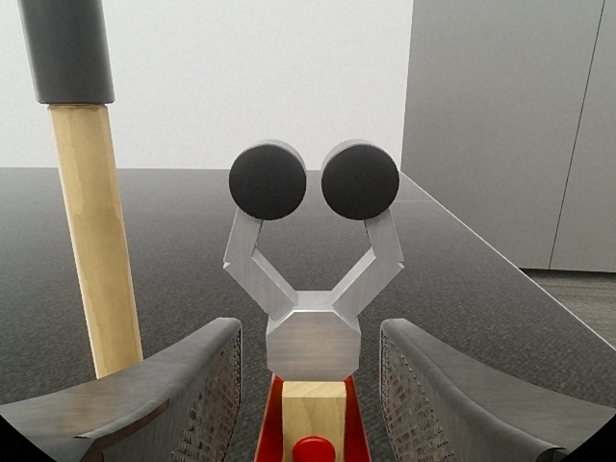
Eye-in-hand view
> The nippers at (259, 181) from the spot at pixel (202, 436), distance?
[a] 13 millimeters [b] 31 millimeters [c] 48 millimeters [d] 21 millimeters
c
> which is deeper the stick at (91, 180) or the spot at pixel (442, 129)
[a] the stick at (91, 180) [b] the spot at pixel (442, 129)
b
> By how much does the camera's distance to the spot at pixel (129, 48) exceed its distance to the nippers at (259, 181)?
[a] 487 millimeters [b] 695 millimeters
b
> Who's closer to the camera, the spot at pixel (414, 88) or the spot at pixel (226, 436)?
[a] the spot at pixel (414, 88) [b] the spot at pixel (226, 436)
b
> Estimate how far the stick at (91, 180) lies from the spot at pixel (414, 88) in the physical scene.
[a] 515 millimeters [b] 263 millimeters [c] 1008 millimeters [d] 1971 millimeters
d
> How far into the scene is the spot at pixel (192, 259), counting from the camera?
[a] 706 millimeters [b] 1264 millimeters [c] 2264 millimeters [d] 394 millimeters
d
